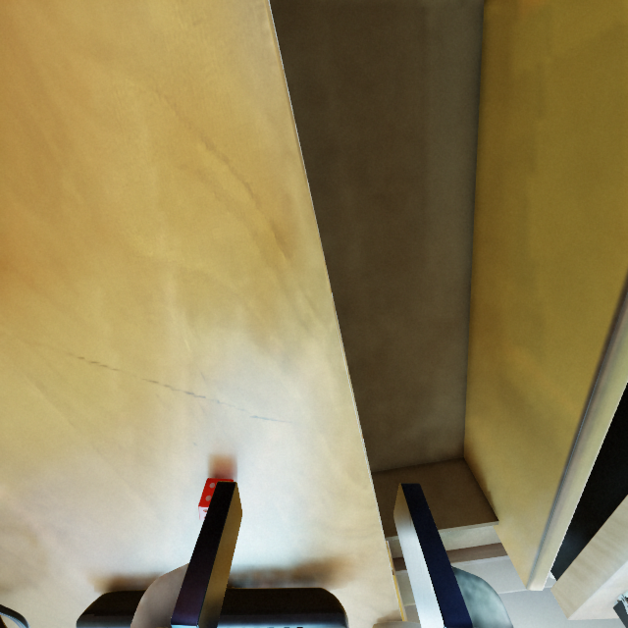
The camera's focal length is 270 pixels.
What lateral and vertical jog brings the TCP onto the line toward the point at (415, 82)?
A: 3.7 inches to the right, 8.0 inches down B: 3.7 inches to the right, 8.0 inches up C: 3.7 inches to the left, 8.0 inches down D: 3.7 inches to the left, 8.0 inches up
B
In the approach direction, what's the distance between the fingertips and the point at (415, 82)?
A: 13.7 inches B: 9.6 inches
B
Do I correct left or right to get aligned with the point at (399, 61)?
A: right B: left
A
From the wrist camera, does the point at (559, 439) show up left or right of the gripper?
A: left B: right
B
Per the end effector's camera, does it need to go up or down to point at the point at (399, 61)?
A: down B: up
B
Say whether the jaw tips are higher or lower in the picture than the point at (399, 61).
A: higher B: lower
B
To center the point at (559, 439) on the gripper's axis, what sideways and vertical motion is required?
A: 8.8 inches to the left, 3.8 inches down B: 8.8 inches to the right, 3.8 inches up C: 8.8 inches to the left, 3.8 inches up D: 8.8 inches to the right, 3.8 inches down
D
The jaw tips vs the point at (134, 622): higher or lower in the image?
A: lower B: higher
B
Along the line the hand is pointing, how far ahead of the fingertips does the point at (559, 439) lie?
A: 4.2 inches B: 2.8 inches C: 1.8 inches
A
